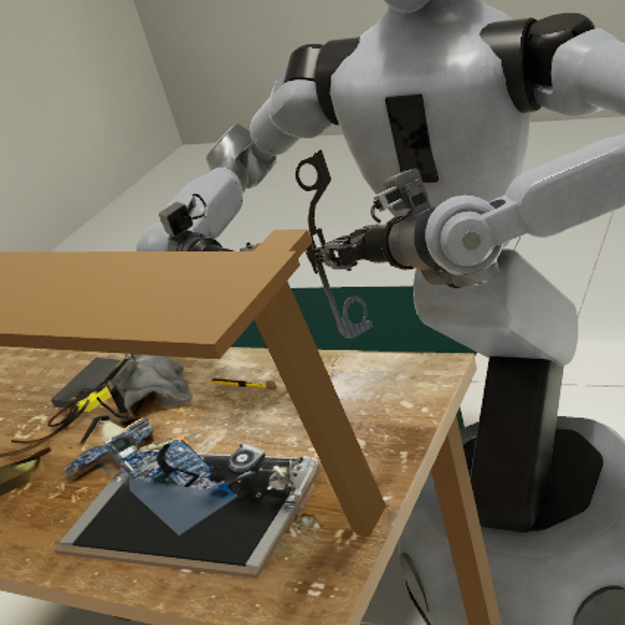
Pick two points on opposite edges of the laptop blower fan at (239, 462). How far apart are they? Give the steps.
Real size ≈ 5.7 cm
Edge pixels: (230, 472), (256, 447)
Size in pixels = sqrt((256 - 230)^2 + (472 - 447)^2) = 36 px
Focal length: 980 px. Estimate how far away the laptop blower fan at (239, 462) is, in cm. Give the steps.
Distance from the camera = focal length * real size / size in pixels = 980 * 5.7 / 36 = 155.2 cm
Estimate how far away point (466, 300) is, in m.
1.660
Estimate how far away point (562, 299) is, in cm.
194.6
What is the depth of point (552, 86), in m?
1.402
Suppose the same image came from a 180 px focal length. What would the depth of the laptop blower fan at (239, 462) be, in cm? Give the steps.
Distance from the camera = focal length * real size / size in pixels = 180 * 5.7 / 36 = 28.5 cm
